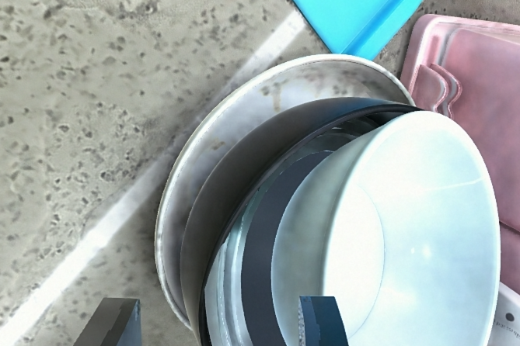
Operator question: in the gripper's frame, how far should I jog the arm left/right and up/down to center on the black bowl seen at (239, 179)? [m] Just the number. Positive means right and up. [-0.003, 0.011]
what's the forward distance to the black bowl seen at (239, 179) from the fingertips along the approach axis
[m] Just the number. 0.141
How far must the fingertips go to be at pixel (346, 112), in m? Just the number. 0.162
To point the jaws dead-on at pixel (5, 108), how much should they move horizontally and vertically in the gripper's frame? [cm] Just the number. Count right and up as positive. [-10.4, 4.1]
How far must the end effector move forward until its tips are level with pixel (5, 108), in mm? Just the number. 148
